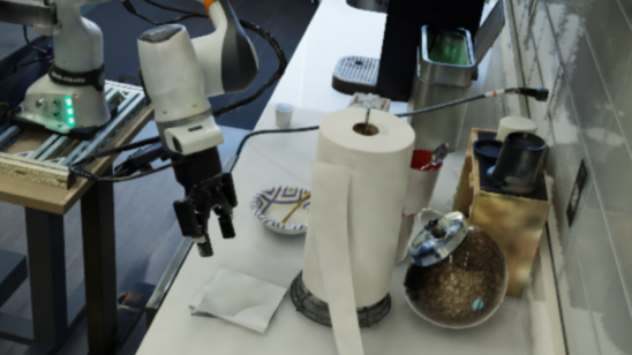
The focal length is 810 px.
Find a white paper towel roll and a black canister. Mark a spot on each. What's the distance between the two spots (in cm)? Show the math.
White paper towel roll: at (365, 244), depth ≈ 122.2 cm
Black canister: at (524, 158), depth ≈ 130.1 cm
Gap in the image plane ≈ 29.9 cm
Depth gap = 130.1 - 122.2 = 7.9 cm
Distance = sqrt(gap in the image plane^2 + depth gap^2) = sqrt(29.9^2 + 7.9^2) = 30.9 cm
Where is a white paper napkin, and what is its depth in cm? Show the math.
Location: (233, 301)
Opposite edges: (201, 290), (277, 308)
Size in pixels = sqrt((277 - 201)^2 + (308 - 290)^2) = 78 px
Real size ≈ 13.2 cm
Distance = focal length * real size / size in pixels = 810 * 13.2 / 78 = 137.1 cm
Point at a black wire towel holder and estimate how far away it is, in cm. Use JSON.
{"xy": [301, 300], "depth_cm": 132.3}
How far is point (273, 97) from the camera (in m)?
2.064
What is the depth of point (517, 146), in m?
1.298
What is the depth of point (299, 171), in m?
1.743
